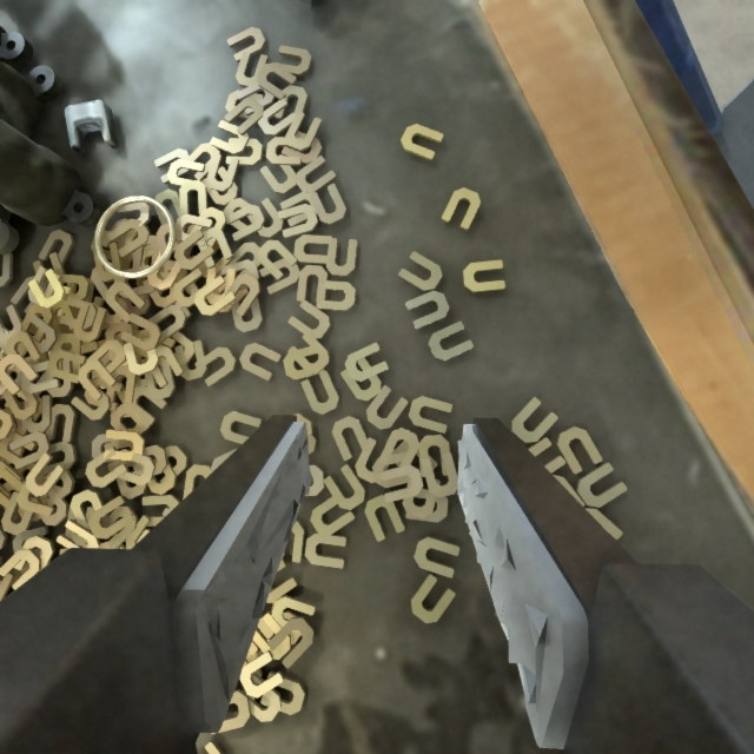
TCP move to the upright dark housing at 40,193 (L/R, U/D, F/B):
108 mm to the left, 58 mm up, 58 mm forward
offset from gripper axis to the point at 430,240:
13 mm to the right, 44 mm up
the white bracket offset left or right of the gripper:
96 mm to the left
gripper-frame in-plane fingertip move to the point at 200,147:
62 mm to the left, 74 mm up
the point at 612,428 lateral side relative to the gripper:
Right
the white bracket up/down from approach axis (gripper frame):
85 mm up
